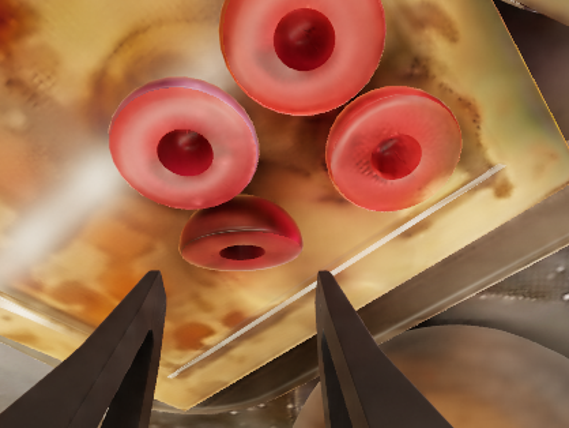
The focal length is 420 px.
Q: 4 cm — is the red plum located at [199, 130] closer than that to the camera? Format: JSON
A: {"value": false}
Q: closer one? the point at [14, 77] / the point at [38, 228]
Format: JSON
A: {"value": "point at [14, 77]"}
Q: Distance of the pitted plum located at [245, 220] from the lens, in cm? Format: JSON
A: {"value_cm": 10.7}
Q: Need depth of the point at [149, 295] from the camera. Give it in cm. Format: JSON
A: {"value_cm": 10.4}
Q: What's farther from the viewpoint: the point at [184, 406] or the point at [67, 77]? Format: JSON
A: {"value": "point at [184, 406]"}
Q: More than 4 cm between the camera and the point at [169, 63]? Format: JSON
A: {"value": true}
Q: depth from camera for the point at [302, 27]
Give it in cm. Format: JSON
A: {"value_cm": 9.2}
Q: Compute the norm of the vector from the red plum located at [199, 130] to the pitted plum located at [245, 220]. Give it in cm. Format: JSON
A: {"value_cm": 2.6}
